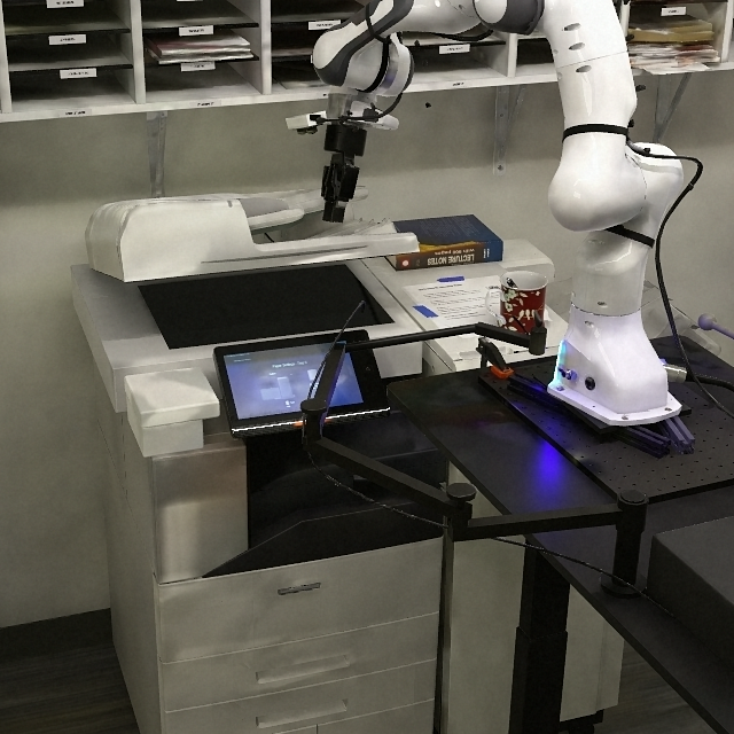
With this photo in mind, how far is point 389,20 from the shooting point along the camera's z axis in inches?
92.50

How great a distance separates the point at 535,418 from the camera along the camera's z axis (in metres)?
2.29

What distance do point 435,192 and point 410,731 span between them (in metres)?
1.20

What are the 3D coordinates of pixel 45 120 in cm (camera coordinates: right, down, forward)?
(-65.7, -50.3, 294.7)

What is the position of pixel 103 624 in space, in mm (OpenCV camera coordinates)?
(-635, 621, 3478)

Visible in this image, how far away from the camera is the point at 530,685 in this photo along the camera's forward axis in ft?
8.72

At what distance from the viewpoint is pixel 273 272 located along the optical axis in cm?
295.7

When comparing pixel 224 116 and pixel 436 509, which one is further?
pixel 224 116

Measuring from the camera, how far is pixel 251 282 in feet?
9.53

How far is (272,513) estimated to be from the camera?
2.63m

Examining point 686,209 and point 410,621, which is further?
point 686,209

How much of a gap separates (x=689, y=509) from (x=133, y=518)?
116.0 cm

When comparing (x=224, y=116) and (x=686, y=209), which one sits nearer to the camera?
(x=224, y=116)

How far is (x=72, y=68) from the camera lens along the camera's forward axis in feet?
8.63

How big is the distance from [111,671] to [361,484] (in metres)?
1.08

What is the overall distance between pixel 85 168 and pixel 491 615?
124.4cm

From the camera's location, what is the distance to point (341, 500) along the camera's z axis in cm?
266.4
